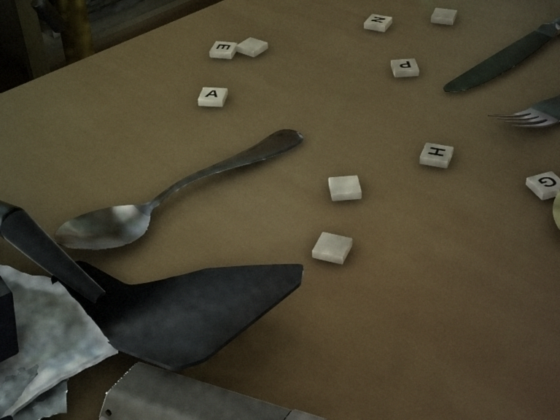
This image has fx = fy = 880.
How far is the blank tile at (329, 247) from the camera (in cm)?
51.8
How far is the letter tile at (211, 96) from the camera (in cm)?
65.2
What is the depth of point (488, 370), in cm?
43.9
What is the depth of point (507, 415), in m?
0.416
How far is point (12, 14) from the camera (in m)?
1.975
